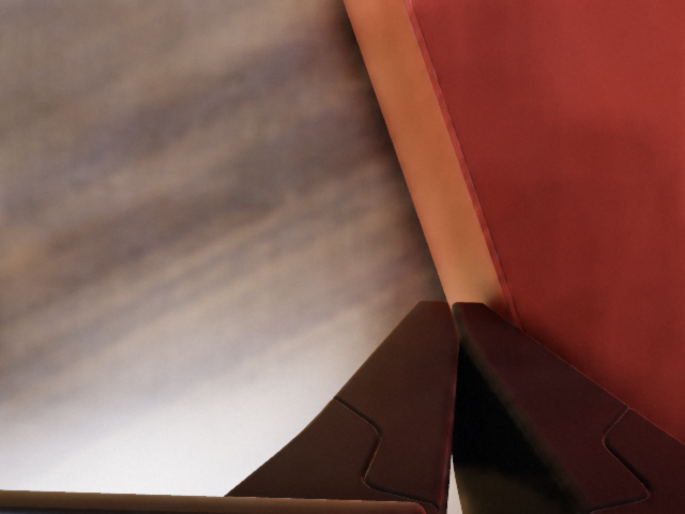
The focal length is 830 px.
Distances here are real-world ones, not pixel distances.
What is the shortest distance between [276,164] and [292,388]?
0.035m

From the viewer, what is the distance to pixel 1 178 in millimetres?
121

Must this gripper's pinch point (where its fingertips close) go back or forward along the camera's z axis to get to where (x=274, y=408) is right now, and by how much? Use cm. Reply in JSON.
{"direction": "forward", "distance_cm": 1.9}

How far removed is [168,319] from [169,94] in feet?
0.111

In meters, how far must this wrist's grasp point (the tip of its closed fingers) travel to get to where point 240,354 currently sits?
0.035

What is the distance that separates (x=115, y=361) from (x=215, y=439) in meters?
0.019

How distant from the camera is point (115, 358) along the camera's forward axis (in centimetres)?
12.5

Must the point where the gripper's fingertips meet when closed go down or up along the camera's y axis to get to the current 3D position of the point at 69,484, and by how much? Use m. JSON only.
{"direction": "down", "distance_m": 0.023}

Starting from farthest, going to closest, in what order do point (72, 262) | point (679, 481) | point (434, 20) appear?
point (72, 262) → point (434, 20) → point (679, 481)

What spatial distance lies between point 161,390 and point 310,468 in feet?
0.227

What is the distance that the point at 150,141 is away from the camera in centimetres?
12.4

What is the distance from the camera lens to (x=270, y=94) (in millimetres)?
125

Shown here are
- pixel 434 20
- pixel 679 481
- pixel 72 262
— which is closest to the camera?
pixel 679 481

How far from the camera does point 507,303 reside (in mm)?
95

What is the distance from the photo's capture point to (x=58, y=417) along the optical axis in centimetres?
12.4

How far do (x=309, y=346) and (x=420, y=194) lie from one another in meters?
0.029

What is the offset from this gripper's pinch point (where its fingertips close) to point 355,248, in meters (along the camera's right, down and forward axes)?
(-0.012, -0.012, 0.019)

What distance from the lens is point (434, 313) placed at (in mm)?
99

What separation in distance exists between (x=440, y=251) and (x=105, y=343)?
5.2cm

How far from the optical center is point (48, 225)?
123mm

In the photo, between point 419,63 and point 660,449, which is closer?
point 660,449

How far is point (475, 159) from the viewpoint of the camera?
0.305 ft

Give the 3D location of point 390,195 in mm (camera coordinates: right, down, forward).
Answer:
(7, -10, 128)

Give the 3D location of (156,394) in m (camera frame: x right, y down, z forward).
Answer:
(-0.028, 0.021, 0.126)

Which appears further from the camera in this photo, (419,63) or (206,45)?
(206,45)

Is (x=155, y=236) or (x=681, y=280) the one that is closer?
(x=681, y=280)

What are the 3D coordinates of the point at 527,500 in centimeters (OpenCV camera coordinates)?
(1.6, 2.0, 6.9)
